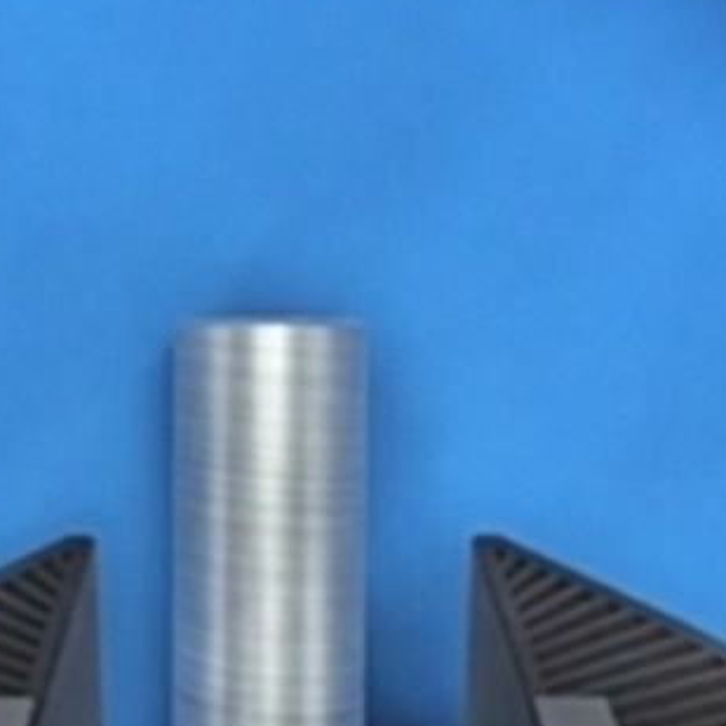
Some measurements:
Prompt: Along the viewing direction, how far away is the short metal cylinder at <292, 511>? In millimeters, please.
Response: 191 millimeters from the camera.

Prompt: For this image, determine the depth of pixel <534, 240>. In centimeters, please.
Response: Approximately 21.6 centimeters.

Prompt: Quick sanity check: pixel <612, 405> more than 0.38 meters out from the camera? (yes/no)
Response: No.

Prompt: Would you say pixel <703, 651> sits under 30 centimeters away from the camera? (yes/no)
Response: Yes.

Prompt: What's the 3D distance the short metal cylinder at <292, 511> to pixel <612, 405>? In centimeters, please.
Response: About 5.1 centimeters.

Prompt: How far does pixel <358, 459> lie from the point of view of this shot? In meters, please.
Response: I'd say 0.198 meters.

